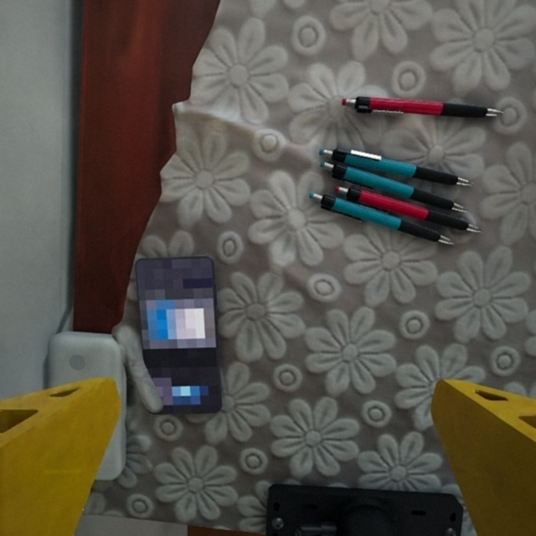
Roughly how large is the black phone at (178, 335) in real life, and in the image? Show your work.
Actual size ≈ 16.1 cm
Endpoints: (174, 257), (183, 414)
Size in the image = √((183 - 174)² + (414 - 257)²) = 157 px
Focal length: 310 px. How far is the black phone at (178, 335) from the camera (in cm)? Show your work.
Depth = focal length × actual size / size in the image = 310 × 16.1 / 157 = 31.8 cm
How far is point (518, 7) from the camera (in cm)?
26.4
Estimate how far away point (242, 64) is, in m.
0.275
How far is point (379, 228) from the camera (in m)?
0.290
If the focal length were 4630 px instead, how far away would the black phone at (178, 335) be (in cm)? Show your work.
Depth = focal length × actual size / size in the image = 4630 × 16.1 / 157 = 474.8 cm
